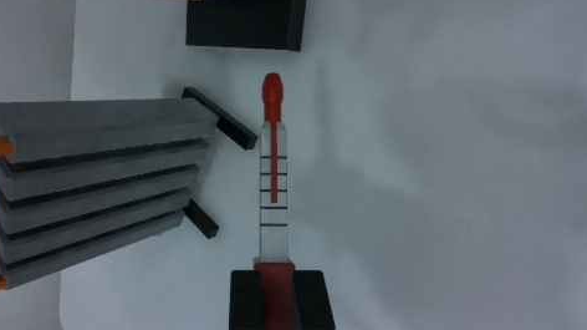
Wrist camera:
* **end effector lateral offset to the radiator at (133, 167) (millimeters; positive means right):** -70
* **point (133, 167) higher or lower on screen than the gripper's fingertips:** higher
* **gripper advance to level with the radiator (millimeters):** 92
